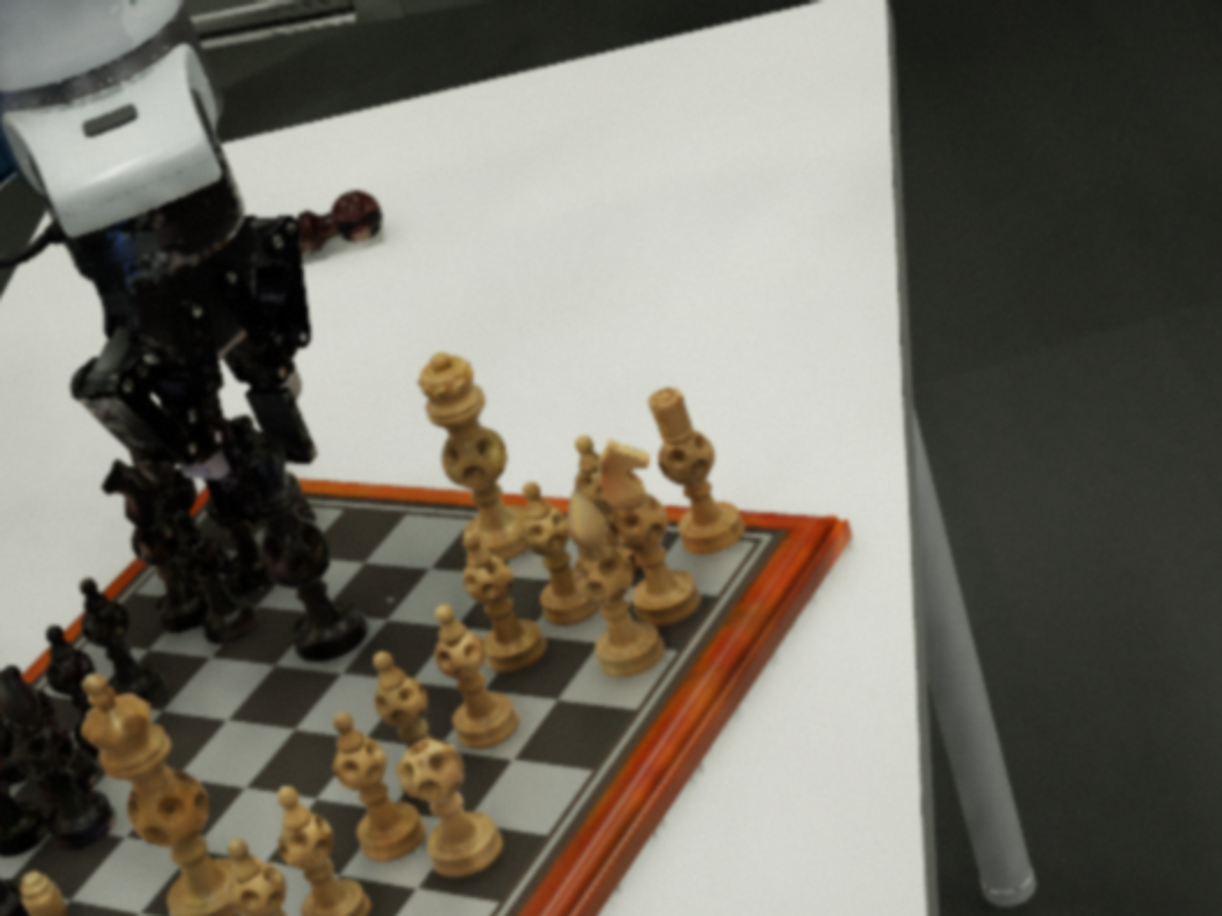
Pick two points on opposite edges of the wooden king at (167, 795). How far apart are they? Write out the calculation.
Actual size: about 3.0 cm
Endpoints: (128, 814), (196, 781)
Size in the image = sqrt((196 - 128)^2 + (814 - 781)^2) = 76 px
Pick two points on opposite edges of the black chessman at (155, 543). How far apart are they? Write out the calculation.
Actual size: about 9.1 cm
Endpoints: (120, 459), (192, 630)
Size in the image = sqrt((192 - 120)^2 + (630 - 459)^2) = 186 px
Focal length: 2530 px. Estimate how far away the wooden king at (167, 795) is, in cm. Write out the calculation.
Distance = focal length * actual size / size in the image = 2530 * 3.0 / 76 = 99.9 cm
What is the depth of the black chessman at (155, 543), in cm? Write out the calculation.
Distance = focal length * actual size / size in the image = 2530 * 9.1 / 186 = 123.8 cm
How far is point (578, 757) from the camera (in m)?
1.046
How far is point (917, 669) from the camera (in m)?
1.063
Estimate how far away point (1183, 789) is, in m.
2.046
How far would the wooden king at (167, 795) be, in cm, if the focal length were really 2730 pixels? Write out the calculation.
Distance = focal length * actual size / size in the image = 2730 * 3.0 / 76 = 107.8 cm
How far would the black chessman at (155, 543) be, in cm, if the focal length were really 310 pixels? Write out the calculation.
Distance = focal length * actual size / size in the image = 310 * 9.1 / 186 = 15.2 cm
